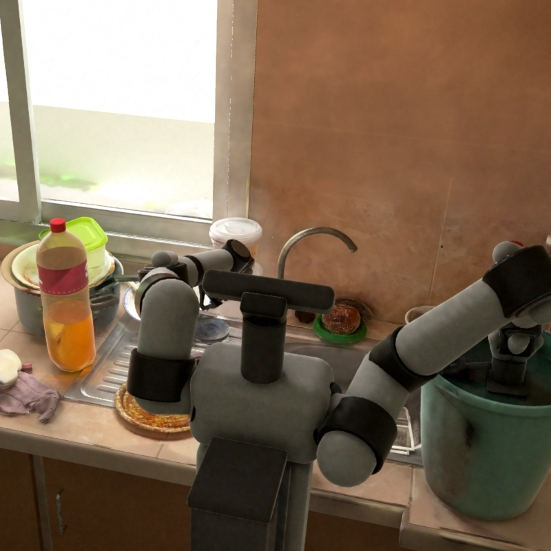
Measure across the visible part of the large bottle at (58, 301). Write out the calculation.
Actual size ≈ 10.0 cm
Edges: (42, 303), (89, 299)
Apparent size = √((89 - 42)² + (303 - 299)²) = 47 px
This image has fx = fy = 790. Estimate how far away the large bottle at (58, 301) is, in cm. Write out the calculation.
Depth = focal length × actual size / apparent size = 790 × 10.0 / 47 = 168.1 cm
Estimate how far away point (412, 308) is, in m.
1.930
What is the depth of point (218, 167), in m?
2.007
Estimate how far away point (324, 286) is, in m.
1.040
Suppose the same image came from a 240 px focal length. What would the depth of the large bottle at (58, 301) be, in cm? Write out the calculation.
Depth = focal length × actual size / apparent size = 240 × 10.0 / 47 = 51.1 cm
